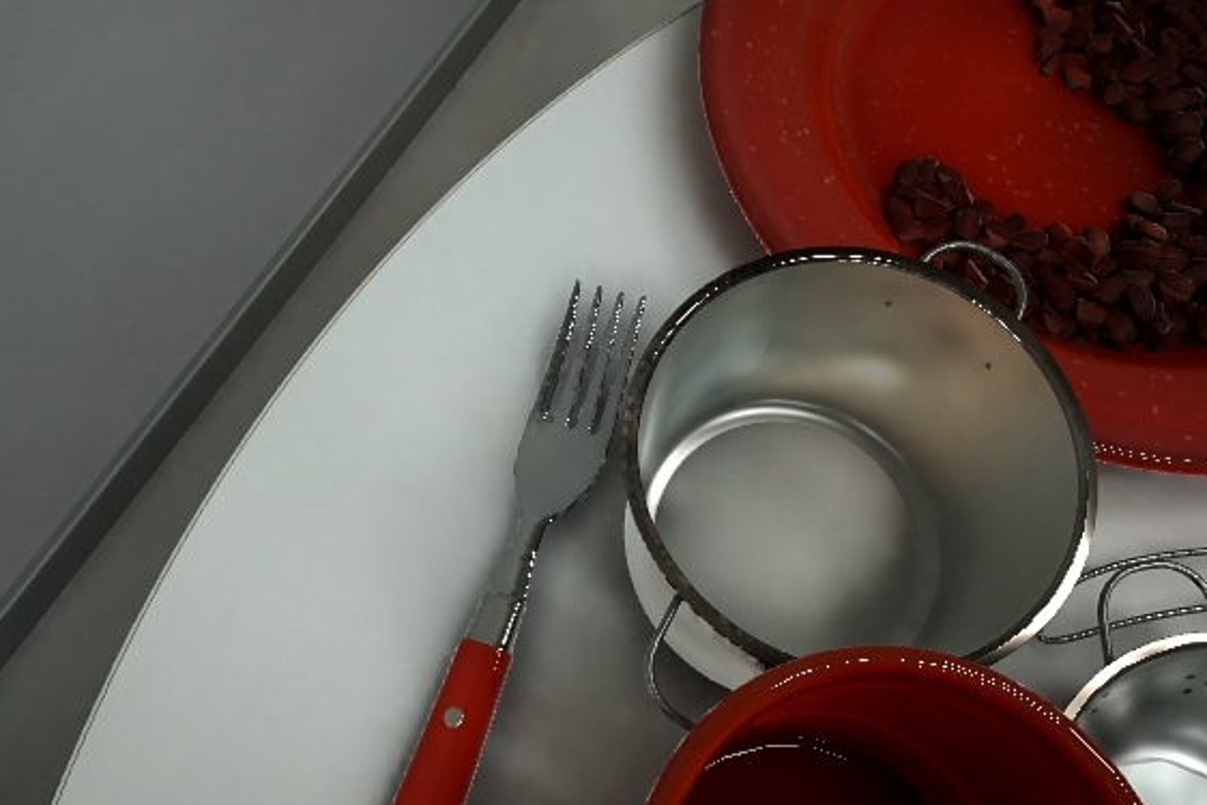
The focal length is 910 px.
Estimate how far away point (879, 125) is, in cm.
29.1
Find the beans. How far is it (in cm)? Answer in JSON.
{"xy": [1154, 202], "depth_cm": 27.9}
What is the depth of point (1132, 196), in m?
0.28
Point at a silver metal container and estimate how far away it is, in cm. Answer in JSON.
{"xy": [976, 490], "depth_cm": 22.9}
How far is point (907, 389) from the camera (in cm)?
23.5
